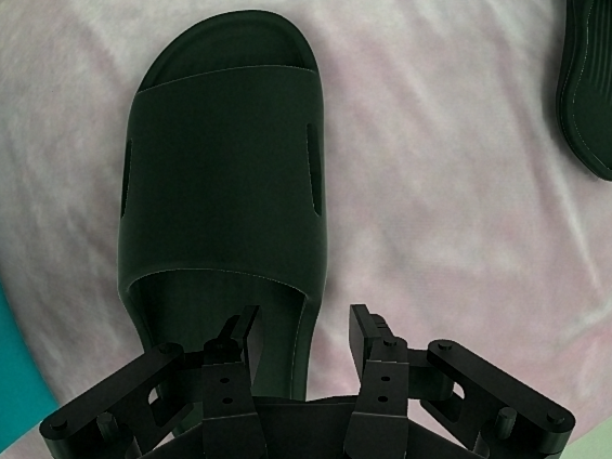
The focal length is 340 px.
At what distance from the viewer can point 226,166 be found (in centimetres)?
12.2

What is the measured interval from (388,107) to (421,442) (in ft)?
0.55

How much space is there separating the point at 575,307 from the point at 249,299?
0.23 metres

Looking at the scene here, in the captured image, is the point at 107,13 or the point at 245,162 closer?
the point at 245,162

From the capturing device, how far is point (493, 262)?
7.28 inches

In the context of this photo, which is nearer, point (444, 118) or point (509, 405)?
point (509, 405)

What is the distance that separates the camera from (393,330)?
0.617 ft

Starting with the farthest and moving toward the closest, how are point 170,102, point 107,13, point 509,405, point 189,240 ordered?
point 107,13
point 170,102
point 189,240
point 509,405

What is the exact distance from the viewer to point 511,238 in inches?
7.23

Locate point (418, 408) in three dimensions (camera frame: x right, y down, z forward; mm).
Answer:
(73, 118, 192)

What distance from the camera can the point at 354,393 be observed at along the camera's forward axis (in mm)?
191

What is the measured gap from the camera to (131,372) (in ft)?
0.28

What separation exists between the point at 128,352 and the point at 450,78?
26.6cm

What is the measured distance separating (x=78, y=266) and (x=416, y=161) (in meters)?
0.22

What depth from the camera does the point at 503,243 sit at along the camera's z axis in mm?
184

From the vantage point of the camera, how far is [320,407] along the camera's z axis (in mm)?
77

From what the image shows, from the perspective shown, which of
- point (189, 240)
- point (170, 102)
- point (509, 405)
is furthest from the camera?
point (170, 102)

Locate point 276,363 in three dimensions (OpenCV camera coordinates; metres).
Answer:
(-0.017, 0.073, 0.175)

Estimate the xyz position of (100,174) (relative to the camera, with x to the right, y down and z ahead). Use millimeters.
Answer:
(-128, -34, 182)

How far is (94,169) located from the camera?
0.18 meters

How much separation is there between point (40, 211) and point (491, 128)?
301 millimetres

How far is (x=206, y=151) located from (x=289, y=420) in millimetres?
98

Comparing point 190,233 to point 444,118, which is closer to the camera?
point 190,233
